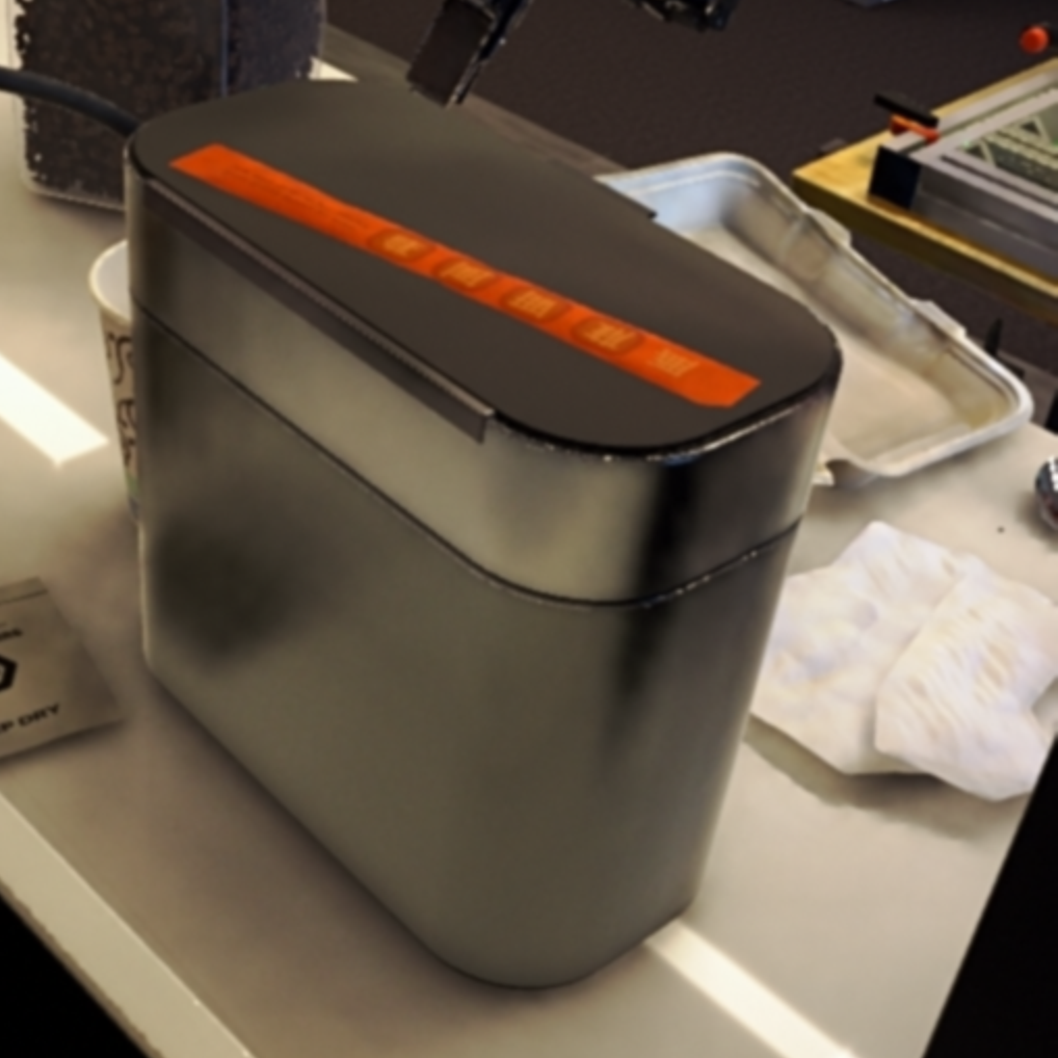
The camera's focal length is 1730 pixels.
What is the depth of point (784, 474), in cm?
48.4
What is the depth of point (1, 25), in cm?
120.5
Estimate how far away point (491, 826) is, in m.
0.53
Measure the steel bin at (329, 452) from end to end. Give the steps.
Real size ≈ 24.9 cm
Endpoints: (323, 847), (515, 145)
Size in pixels = √((515 - 323)² + (847 - 145)²) = 728 px
